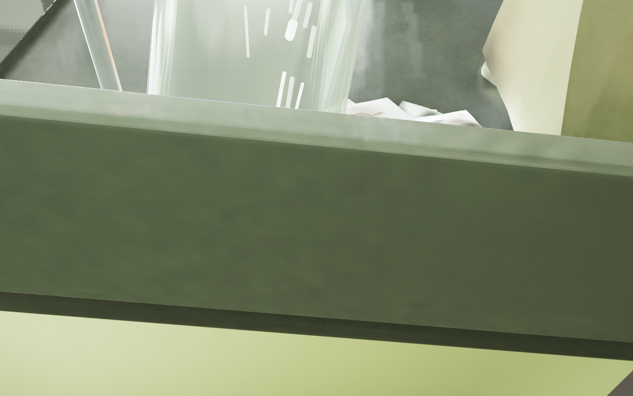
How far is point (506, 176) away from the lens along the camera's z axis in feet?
0.678

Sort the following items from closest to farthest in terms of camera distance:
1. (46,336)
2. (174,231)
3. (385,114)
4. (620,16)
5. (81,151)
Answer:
(81,151)
(174,231)
(620,16)
(46,336)
(385,114)

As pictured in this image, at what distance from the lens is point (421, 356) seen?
314 millimetres

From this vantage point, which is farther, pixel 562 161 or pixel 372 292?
pixel 372 292

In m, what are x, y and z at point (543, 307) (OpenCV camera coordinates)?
(0.111, 0.054, 0.264)

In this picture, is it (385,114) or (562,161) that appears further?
(385,114)

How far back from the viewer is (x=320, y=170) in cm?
20.7

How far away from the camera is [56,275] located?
256 millimetres

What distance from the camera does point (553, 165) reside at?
0.205m

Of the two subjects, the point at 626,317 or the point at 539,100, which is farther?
the point at 539,100

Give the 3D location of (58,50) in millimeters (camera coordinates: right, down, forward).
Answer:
(-197, -113, 412)

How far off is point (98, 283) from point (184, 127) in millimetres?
107

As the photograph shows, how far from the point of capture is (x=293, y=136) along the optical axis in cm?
20.1

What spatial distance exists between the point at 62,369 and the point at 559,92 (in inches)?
13.31

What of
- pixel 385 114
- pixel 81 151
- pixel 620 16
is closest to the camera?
pixel 81 151

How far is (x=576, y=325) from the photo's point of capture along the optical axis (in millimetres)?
275

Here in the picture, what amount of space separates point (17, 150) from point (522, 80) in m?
0.279

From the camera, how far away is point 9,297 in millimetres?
279

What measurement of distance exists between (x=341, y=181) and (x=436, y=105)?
0.227 m

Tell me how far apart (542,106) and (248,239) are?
0.195m

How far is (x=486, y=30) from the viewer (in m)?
0.516

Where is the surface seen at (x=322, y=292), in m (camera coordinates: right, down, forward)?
(0.003, 0.046, 0.260)

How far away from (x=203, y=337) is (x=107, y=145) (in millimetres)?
144
